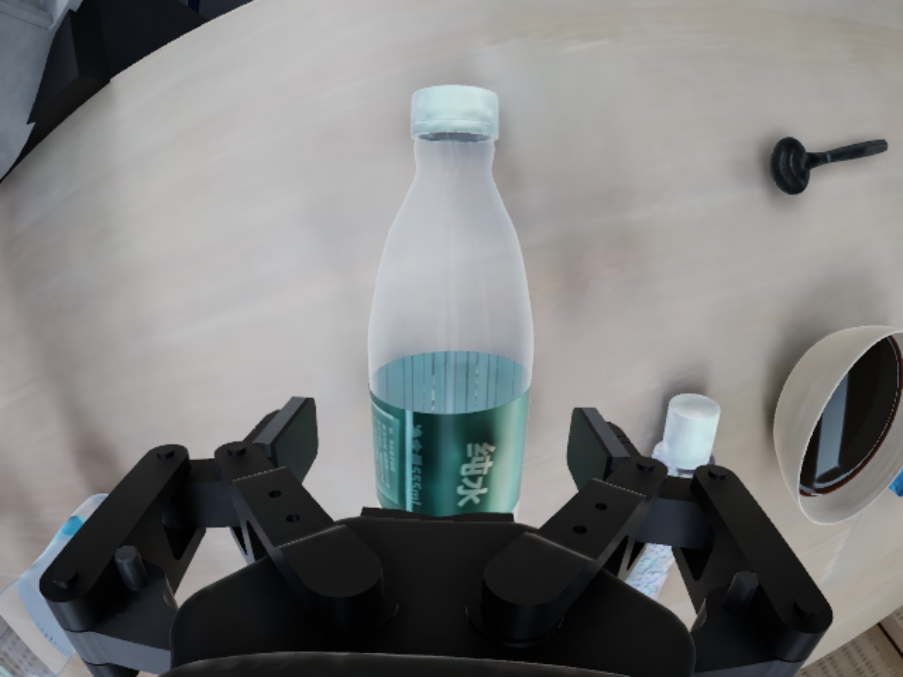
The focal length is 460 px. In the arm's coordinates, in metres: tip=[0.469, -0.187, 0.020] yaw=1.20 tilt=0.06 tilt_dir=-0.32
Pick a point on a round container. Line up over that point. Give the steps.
Round container: pixel (858, 395)
Going straight down, the gripper lands at: (446, 360)
Offset right in the picture ≈ 0.231 m
Offset up in the picture ≈ -0.004 m
Picture right, in the arm's axes = (cos(yaw), sin(yaw)) = (cos(1.20), sin(1.20)) = (0.362, 0.932)
Picture up, in the arm's axes = (-sin(yaw), cos(yaw)) = (-0.932, 0.362)
Move = offset right × picture right + offset up × picture up = 0.231 × (0.362, 0.932) + (-0.004) × (-0.932, 0.362) = (0.087, 0.214) m
Target = tip + move = (0.469, -0.187) + (0.087, 0.214) = (0.556, 0.027) m
Distance to move = √(0.087² + 0.214²) = 0.231 m
Lined up to begin with (within 0.02 m)? 0.231 ≥ 0.02, so no
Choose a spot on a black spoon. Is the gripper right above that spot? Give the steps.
Black spoon: pixel (797, 164)
Going straight down, the gripper lands at: (446, 360)
Offset right in the picture ≈ 0.178 m
Offset up in the picture ≈ 0.113 m
Picture right, in the arm's axes = (cos(yaw), sin(yaw)) = (cos(1.20), sin(1.20)) = (0.362, 0.932)
Picture up, in the arm's axes = (-sin(yaw), cos(yaw)) = (-0.932, 0.362)
Move = offset right × picture right + offset up × picture up = 0.178 × (0.362, 0.932) + 0.113 × (-0.932, 0.362) = (-0.041, 0.207) m
Target = tip + move = (0.469, -0.187) + (-0.041, 0.207) = (0.428, 0.020) m
Distance to move = √((-0.041)² + 0.207²) = 0.211 m
Lined up (within 0.02 m)? 0.211 ≥ 0.02, so no
